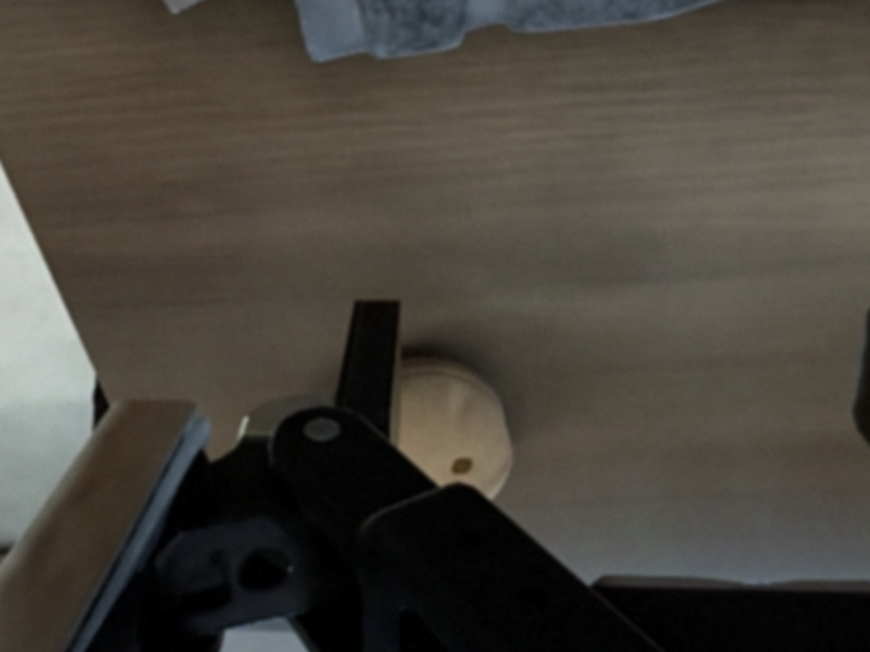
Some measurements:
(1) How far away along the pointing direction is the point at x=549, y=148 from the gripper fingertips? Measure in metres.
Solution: Approx. 0.057 metres.
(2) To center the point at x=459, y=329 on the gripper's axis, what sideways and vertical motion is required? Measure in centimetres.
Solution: The gripper should go 2.6 centimetres to the left and 3.9 centimetres down.
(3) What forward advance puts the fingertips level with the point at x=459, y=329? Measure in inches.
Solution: Roughly 3.1 inches.
